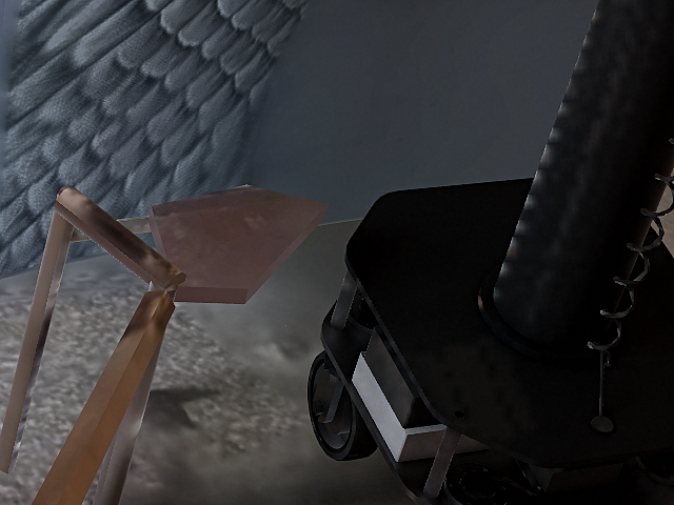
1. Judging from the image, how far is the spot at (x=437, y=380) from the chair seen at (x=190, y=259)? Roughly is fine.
1 ft
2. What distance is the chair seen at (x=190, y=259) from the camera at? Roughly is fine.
11 ft
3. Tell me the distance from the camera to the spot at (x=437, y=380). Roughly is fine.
11 ft
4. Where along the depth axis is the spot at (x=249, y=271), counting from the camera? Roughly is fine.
11 ft
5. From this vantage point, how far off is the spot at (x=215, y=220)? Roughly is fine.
11 ft
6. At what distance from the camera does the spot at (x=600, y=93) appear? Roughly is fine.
10 ft
